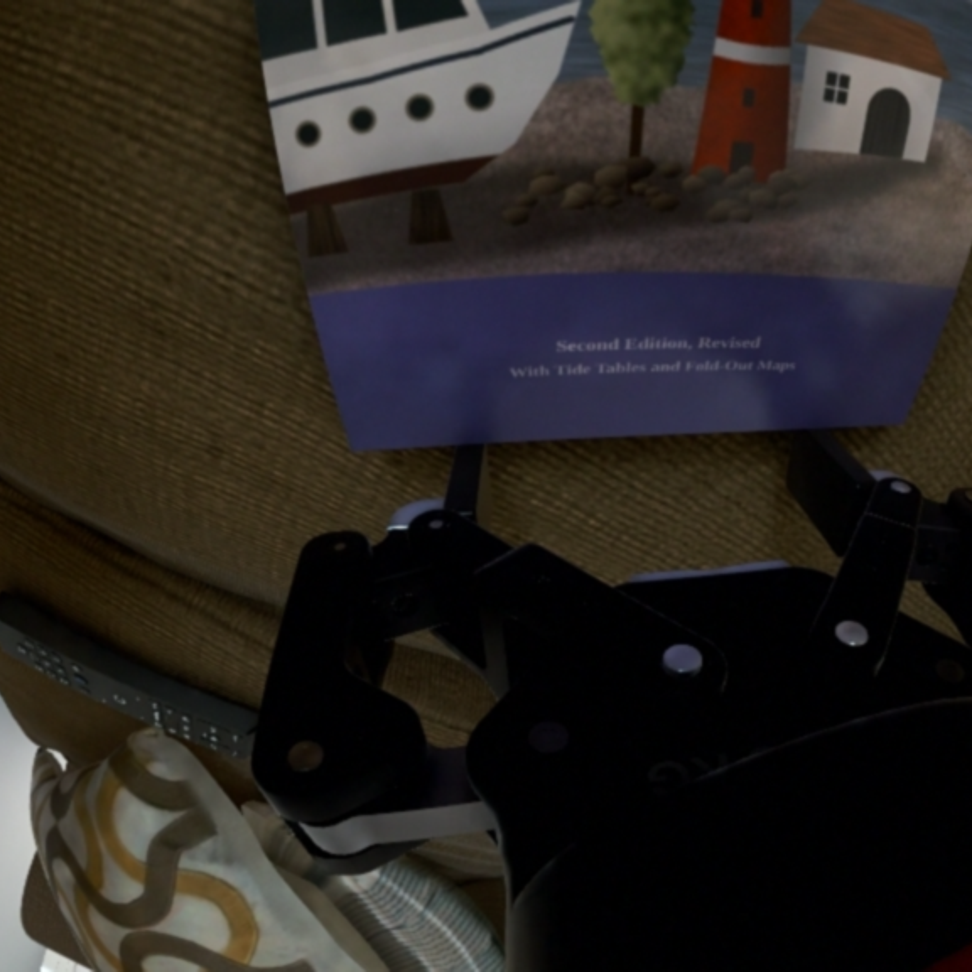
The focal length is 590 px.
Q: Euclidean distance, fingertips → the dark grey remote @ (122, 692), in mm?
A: 293
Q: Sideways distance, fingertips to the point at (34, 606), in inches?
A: left 12.5
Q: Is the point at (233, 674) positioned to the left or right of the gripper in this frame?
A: left
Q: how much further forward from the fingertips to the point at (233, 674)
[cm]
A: 3.2
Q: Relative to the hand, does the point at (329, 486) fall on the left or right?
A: left
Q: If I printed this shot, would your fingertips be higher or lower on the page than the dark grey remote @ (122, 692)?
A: higher
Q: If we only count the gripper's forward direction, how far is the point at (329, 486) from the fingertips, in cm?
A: 0.9
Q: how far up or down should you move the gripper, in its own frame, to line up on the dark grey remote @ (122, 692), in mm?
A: down 145
